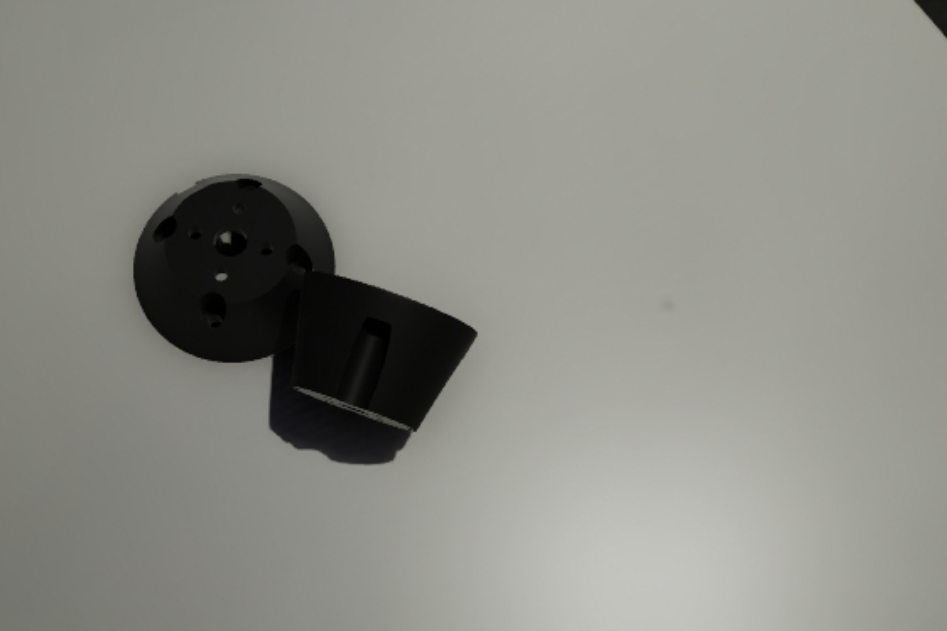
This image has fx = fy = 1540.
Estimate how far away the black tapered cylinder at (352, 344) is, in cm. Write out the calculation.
Real size ≈ 5.4 cm
Opposite edges: (297, 324), (448, 379)
Size in pixels = √((448 − 297)² + (379 − 324)²) = 161 px
Distance = focal length × real size / size in pixels = 1540 × 5.4 / 161 = 51.7 cm
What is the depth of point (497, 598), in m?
0.514
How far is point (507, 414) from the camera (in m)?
0.541
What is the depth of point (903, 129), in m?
0.588
